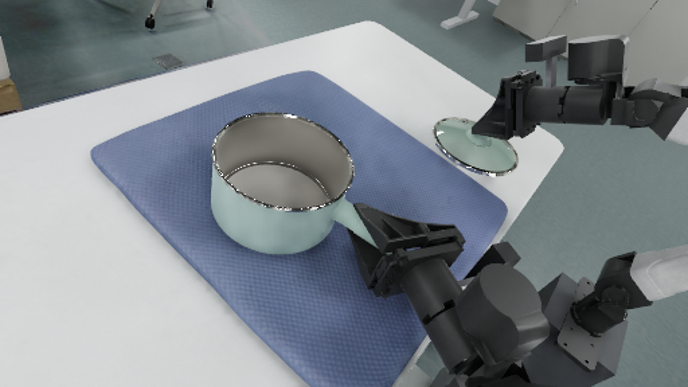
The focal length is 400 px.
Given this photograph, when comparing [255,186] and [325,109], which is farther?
[325,109]

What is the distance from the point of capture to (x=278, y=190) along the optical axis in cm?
55.9

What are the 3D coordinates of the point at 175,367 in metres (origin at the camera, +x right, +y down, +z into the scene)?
(-0.164, 0.169, 0.392)

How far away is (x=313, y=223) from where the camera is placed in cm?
46.4

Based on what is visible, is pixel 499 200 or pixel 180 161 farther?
pixel 499 200

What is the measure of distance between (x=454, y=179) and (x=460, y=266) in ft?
0.608

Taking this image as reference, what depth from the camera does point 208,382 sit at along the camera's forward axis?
0.392 metres

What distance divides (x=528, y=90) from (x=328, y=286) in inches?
17.28

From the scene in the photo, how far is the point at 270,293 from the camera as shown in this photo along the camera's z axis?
0.456 metres

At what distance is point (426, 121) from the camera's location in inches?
32.57

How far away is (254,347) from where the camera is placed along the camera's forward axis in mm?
426

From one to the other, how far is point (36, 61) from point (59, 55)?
0.093m

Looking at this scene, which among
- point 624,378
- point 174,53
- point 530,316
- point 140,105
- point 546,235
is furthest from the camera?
point 174,53

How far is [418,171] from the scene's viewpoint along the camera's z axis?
26.87 inches

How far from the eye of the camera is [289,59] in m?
0.838

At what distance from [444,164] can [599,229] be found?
1.756 m

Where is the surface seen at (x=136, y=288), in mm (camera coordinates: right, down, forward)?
(-223, 102, 433)
